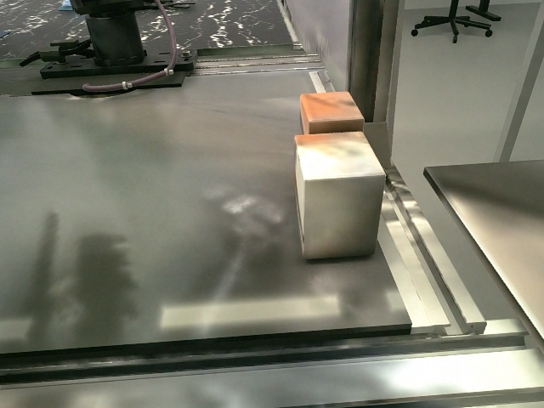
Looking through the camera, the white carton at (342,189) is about twenty-two centimetres away.
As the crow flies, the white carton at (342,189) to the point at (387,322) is seven centimetres.
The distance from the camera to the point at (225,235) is twenty-seven centimetres.
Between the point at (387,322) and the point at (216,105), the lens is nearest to the point at (387,322).
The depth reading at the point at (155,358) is twenty-one centimetres.
